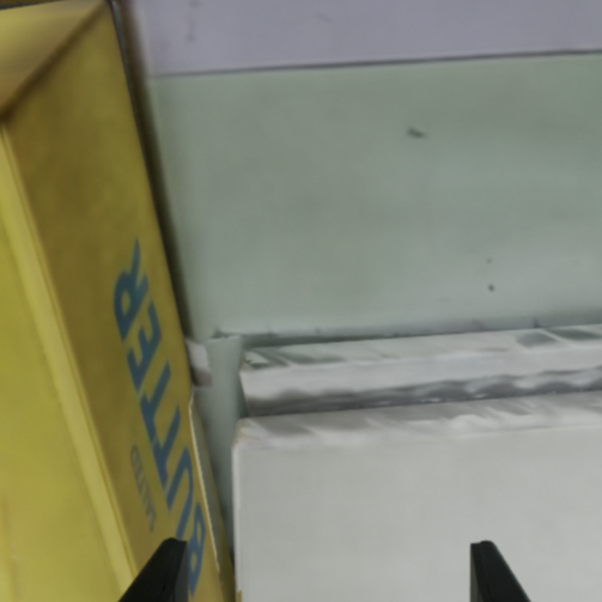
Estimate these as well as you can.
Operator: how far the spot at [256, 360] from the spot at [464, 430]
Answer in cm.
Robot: 4.8cm
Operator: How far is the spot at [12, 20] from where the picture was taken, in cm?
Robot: 25.4cm
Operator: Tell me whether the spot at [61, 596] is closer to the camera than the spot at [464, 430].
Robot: yes
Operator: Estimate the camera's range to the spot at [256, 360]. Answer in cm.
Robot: 29.8cm
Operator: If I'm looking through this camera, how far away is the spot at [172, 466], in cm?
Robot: 27.8cm
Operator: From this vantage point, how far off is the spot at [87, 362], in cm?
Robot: 23.6cm
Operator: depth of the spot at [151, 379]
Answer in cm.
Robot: 26.9cm
